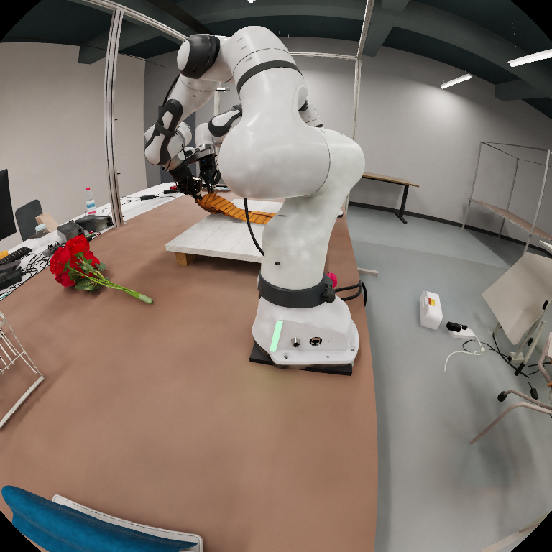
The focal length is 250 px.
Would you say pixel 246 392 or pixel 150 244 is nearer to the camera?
pixel 246 392

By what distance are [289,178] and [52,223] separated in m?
1.67

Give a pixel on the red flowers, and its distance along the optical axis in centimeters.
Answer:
(67,270), 58.7 centimeters

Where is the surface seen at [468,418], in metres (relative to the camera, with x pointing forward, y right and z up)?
(0.928, 1.062, -0.788)

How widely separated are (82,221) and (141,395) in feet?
3.95

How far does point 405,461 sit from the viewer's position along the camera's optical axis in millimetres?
803

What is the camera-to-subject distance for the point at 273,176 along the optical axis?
27.0 centimetres

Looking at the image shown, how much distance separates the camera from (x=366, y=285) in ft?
6.91

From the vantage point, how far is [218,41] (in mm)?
307

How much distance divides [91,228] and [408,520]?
2.01 metres

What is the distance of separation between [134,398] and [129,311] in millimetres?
271

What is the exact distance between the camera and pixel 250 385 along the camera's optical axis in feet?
1.36

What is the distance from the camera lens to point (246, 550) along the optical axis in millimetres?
170

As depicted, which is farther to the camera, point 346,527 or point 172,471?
point 172,471

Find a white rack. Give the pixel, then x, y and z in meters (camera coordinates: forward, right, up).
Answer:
[2, 321], at (0.245, -0.487, -0.081)

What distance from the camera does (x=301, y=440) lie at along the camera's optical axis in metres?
0.32

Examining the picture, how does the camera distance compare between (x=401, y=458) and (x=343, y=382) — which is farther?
(x=401, y=458)

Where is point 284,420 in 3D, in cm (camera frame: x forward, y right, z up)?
(35.5, 1.4, -23.3)

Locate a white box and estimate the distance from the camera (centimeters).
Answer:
[427,306], 165.4 centimeters

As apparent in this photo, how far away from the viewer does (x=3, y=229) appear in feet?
2.08
